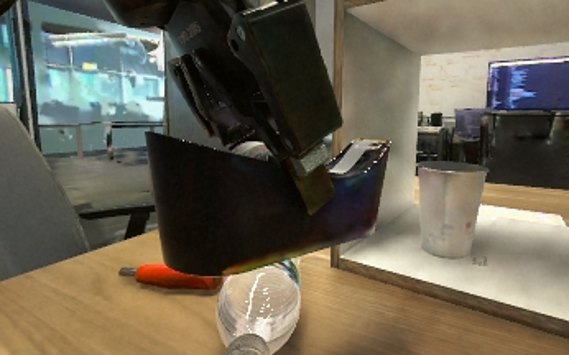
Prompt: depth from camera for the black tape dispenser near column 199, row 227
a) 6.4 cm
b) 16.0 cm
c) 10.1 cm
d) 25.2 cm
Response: b)

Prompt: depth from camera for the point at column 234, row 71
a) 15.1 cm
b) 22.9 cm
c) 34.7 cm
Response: a)

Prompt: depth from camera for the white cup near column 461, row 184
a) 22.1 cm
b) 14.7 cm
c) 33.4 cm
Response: c)

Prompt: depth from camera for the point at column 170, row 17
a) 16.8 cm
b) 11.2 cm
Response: a)

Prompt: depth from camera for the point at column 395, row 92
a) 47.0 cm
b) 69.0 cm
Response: a)

